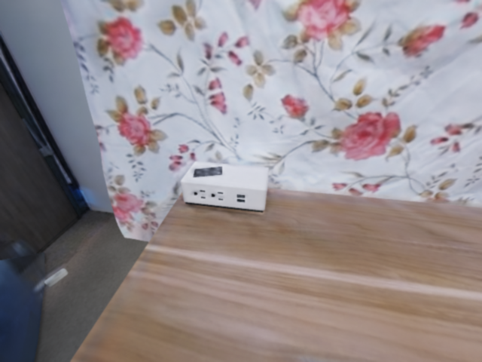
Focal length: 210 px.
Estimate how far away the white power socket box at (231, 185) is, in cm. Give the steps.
True size: about 13.9 cm
Edge pixels: (180, 180), (267, 190)
Apparent size = sqrt((267 - 180)^2 + (190 - 180)^2) = 88 px
Depth = focal length * true size / apparent size = 210 * 13.9 / 88 = 33.2 cm
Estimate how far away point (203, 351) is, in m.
0.198
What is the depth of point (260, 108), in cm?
36.3
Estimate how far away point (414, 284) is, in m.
0.251
